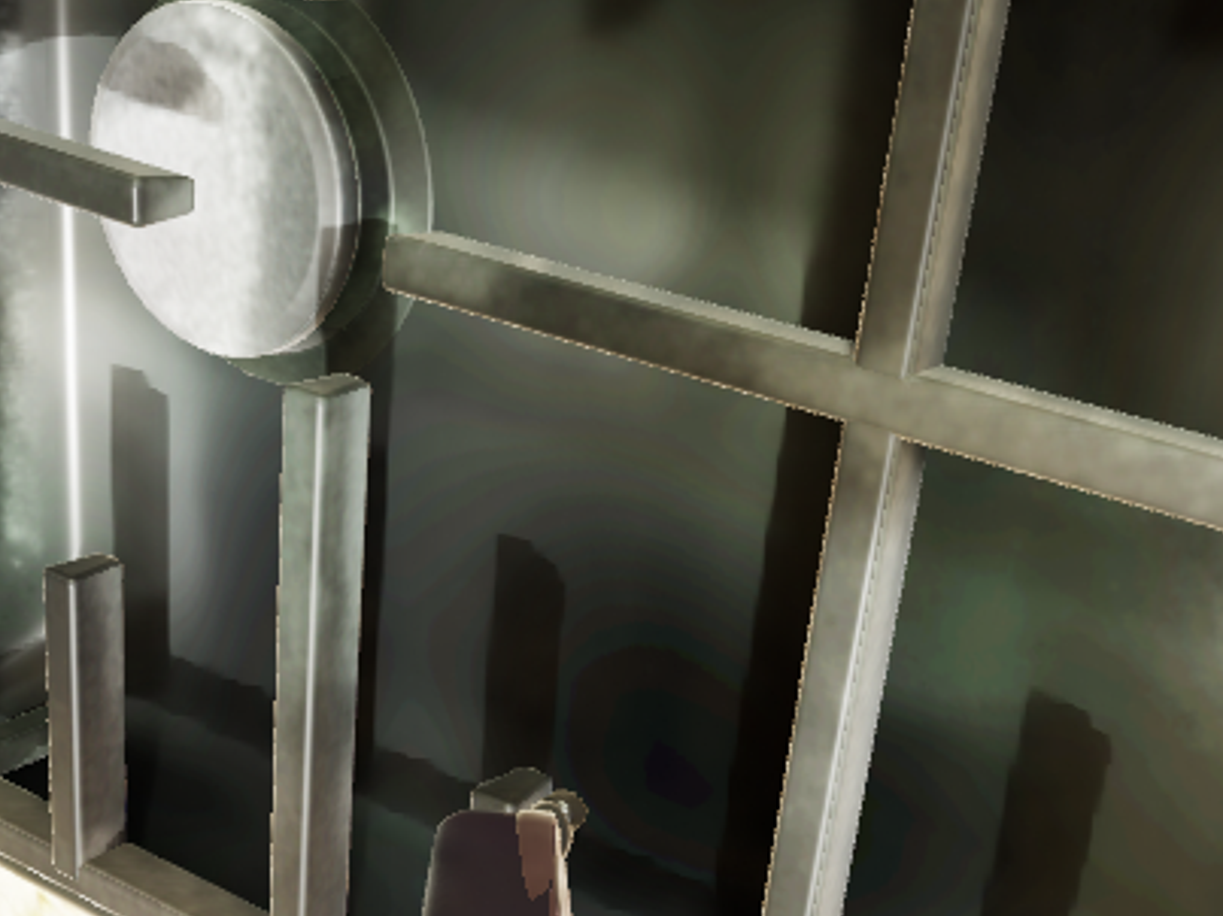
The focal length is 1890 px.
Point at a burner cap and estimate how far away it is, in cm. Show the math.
Pixel: (244, 101)
Endpoints: (205, 0), (248, 357)
Span in pixels = sqrt((248 - 205)**2 + (357 - 0)**2) = 360 px
Real span ~ 6.1 cm
Distance from the camera = focal length * real span / span in pixels = 1890 * 6.1 / 360 = 32.0 cm
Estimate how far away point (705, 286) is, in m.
0.303
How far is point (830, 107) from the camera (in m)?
0.283
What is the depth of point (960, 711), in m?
0.301
